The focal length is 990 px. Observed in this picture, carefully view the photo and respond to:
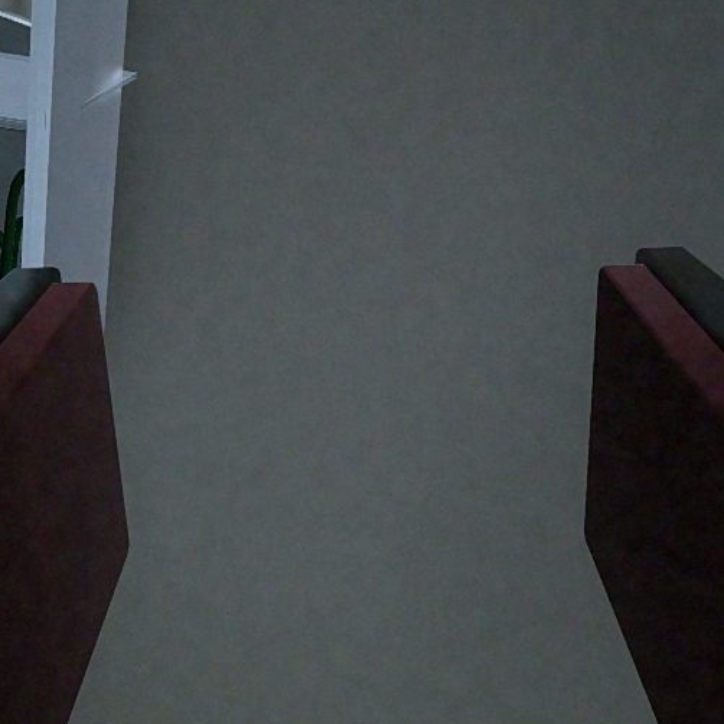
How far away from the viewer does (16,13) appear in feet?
0.33

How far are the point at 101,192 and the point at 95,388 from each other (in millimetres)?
44

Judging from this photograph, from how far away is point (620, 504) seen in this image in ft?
0.23

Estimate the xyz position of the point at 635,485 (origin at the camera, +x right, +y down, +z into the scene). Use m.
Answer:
(0.018, 0.008, 0.065)

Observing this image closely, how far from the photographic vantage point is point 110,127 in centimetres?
10.8

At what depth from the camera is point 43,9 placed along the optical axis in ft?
0.24

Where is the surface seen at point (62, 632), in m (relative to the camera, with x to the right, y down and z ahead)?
(-0.019, 0.017, 0.063)

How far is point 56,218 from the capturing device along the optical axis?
8.7 cm

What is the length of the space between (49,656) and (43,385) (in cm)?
1.6

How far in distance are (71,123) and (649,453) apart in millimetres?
58

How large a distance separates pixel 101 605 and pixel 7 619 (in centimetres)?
1.9

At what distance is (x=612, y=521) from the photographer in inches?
2.81

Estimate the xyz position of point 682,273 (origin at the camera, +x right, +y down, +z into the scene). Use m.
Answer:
(0.022, -0.006, 0.067)

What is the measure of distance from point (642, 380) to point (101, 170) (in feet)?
0.22

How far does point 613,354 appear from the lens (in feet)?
0.23

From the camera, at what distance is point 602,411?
0.07m

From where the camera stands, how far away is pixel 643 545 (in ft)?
0.21
